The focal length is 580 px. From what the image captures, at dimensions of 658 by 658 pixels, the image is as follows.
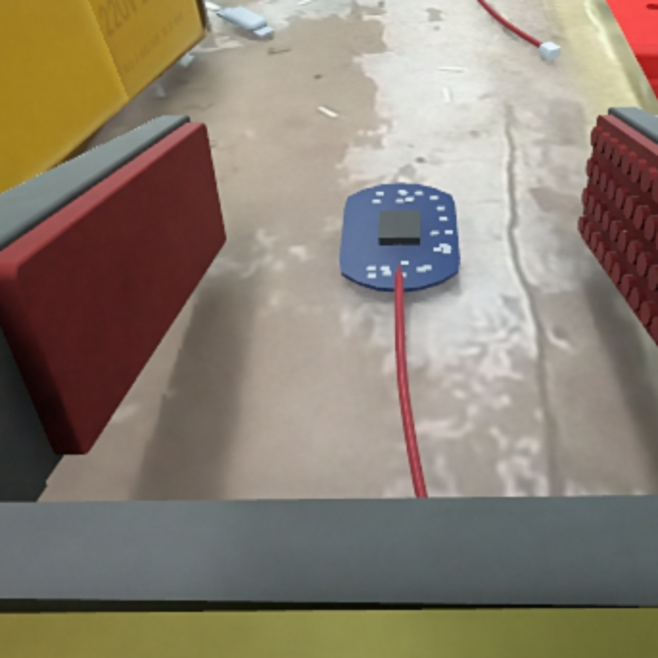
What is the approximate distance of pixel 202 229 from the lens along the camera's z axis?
97mm

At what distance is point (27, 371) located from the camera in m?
0.057

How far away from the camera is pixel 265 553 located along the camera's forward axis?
0.024m

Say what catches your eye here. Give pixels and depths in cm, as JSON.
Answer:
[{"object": "red wire", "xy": [413, 451], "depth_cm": 8.4}, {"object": "blue circuit board", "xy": [409, 240], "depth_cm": 11.0}]

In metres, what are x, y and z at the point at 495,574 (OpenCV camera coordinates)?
(0.007, 0.009, 0.022)

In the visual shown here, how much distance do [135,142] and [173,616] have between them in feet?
0.246

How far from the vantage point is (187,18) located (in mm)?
158

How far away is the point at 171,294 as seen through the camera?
3.32 inches

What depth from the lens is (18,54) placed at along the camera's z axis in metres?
0.119

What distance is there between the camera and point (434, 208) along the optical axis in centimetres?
11.7

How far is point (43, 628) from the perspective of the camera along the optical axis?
0.86 inches

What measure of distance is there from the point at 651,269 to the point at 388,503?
6.0 centimetres

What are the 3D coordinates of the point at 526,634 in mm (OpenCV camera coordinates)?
(7, 10, 19)
